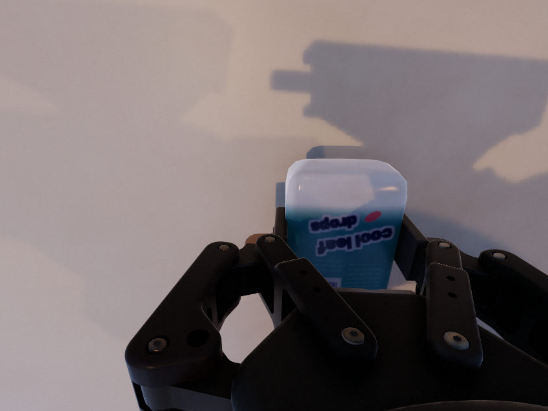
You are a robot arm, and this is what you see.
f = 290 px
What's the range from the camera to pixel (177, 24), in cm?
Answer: The camera is 17.9 cm from pixel (177, 24).
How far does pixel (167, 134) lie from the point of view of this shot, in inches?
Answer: That's 8.1 in.
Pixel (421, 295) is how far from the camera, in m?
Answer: Estimated at 0.095 m.
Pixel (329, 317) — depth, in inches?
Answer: About 3.0 in from the camera.
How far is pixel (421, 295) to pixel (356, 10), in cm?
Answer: 16.4 cm
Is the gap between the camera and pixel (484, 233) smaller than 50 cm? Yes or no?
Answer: yes
